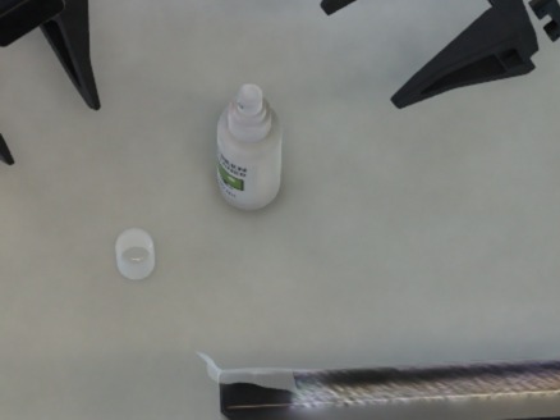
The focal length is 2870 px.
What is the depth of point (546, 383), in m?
1.188
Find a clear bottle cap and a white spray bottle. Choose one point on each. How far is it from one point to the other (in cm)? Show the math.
Clear bottle cap: pixel (132, 246), depth ≈ 162.2 cm
White spray bottle: pixel (247, 186), depth ≈ 163.0 cm
Gap across the image ≈ 7.3 cm
Depth gap = 163.0 - 162.2 = 0.8 cm
Distance = sqrt(gap across the image^2 + depth gap^2) = sqrt(7.3^2 + 0.8^2) = 7.3 cm
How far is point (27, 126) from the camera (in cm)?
167.8
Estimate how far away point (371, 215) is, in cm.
166.7
